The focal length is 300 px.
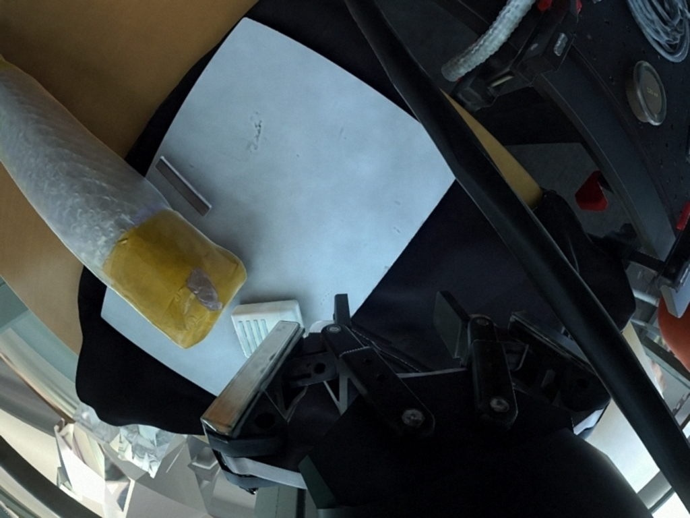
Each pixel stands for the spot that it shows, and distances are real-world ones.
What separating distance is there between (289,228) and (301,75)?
10.9 centimetres

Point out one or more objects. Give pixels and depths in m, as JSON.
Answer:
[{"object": "flat metal stick", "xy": [187, 191], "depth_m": 0.198}]

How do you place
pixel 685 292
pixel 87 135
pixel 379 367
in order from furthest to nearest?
pixel 685 292
pixel 87 135
pixel 379 367

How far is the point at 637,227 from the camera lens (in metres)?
0.206

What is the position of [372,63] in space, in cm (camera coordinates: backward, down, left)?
(-18.9, -14.2, -2.0)

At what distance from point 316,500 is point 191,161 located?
218 mm

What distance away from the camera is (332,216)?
8.36 inches

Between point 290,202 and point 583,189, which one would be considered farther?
point 583,189

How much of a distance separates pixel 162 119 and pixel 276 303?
16.9cm

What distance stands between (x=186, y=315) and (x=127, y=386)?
0.554 feet

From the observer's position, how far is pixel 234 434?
6.6 centimetres

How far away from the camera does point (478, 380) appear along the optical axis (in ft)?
0.268

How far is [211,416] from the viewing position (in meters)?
0.067

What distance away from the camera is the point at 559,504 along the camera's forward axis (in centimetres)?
2.5

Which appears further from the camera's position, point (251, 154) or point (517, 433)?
point (251, 154)

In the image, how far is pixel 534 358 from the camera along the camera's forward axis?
114mm

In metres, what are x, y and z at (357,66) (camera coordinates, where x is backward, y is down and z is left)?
(-0.188, -0.139, -0.009)

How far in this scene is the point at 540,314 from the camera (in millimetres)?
231
